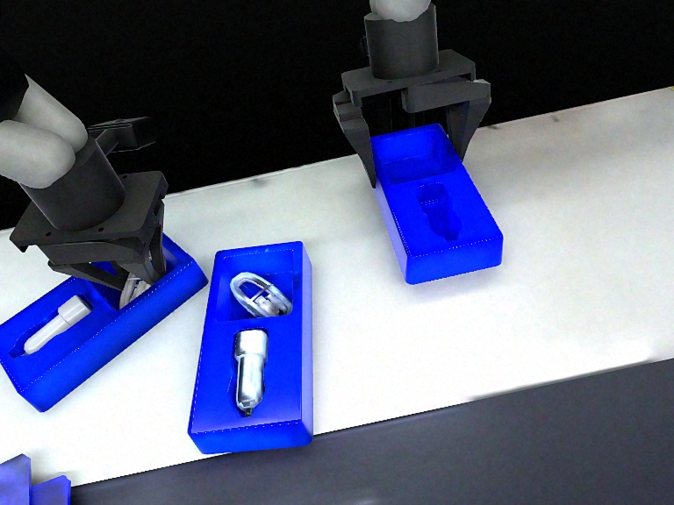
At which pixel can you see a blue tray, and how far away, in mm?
(423, 240), 388 mm

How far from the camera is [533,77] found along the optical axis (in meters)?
1.84

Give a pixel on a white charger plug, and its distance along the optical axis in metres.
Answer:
(73, 314), 0.396 metres

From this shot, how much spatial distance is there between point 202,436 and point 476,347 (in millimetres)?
206

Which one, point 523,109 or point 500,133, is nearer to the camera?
point 500,133

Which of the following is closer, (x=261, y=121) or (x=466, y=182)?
(x=466, y=182)

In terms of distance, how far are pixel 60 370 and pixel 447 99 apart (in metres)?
0.37

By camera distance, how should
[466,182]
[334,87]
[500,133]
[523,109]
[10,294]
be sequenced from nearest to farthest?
[466,182], [10,294], [500,133], [523,109], [334,87]

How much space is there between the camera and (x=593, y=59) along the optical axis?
1863mm

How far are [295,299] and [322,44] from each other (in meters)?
2.09

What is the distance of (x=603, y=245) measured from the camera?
0.41m

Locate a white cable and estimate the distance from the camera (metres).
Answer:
[278,297], 0.406 metres

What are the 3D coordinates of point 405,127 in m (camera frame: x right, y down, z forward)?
(0.143, -0.260, 1.019)

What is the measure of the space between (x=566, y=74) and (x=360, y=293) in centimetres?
178.1

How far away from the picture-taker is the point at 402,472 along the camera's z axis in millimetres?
318

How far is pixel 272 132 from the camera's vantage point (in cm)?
182.9

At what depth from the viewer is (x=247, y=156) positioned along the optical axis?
1.75 m

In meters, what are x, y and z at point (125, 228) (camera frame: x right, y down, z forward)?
(-0.149, -0.017, 0.344)

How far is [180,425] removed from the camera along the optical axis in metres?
0.36

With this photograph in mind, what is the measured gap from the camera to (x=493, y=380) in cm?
35.0
